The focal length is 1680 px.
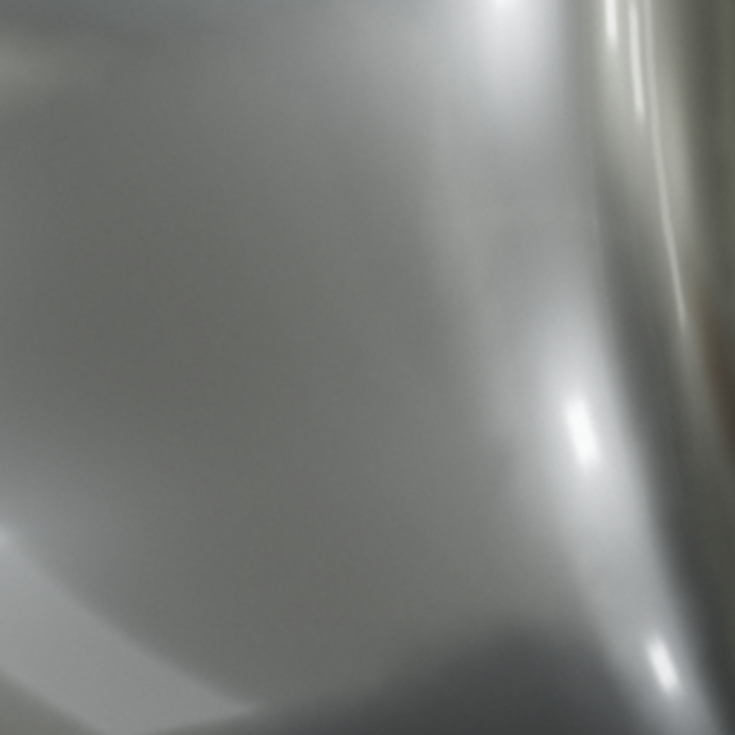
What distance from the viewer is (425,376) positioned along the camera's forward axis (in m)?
0.035

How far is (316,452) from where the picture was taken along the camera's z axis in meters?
0.036

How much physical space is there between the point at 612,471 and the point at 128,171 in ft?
0.042

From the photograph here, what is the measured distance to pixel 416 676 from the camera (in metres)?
0.036

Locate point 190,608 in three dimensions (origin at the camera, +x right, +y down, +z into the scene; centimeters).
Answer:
(-0.4, 0.6, 3.9)

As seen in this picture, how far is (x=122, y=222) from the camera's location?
38mm

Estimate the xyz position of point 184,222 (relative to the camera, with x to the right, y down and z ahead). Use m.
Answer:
(-0.004, -0.003, 0.037)

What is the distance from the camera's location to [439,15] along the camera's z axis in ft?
0.112

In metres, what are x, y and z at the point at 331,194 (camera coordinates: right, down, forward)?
(-0.001, -0.004, 0.035)

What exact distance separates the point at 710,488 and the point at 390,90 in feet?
0.034

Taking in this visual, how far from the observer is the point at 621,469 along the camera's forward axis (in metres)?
0.033

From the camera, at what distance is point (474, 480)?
0.034 metres

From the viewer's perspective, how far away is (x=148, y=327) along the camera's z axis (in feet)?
0.125

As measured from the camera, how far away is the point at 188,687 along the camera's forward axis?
39 mm
